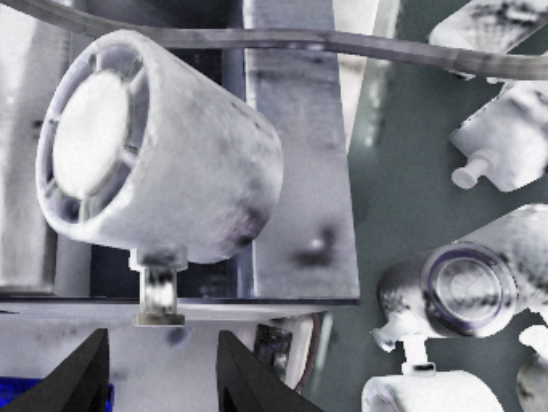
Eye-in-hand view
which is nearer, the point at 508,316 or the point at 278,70 point at 278,70
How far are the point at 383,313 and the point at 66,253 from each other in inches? 9.0
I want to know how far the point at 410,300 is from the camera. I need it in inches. 10.6
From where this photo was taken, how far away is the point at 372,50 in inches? 5.5
